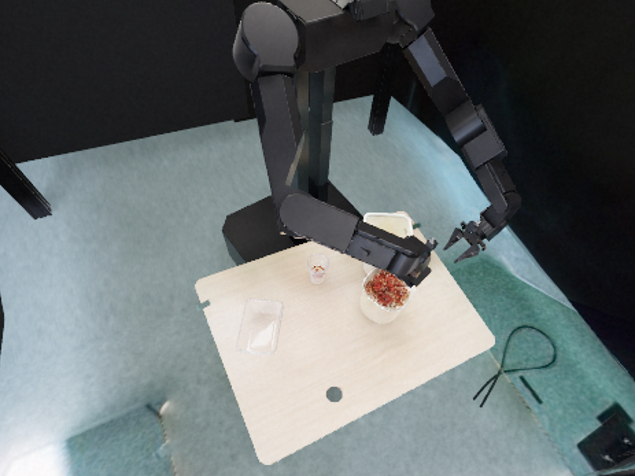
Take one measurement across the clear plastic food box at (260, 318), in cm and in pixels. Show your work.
Actual size ≈ 16.2 cm
Endpoints: (255, 353), (264, 299)
Apparent size = sqrt((264 - 255)^2 + (353 - 299)^2) = 55 px
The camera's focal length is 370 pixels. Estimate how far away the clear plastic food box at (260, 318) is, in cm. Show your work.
Depth = focal length * actual size / apparent size = 370 * 16.2 / 55 = 109.0 cm
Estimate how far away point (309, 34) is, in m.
0.795
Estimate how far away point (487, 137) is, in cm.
106.6
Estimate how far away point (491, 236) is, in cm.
114.3
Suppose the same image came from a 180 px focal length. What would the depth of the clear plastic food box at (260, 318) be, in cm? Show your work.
Depth = focal length * actual size / apparent size = 180 * 16.2 / 55 = 53.0 cm
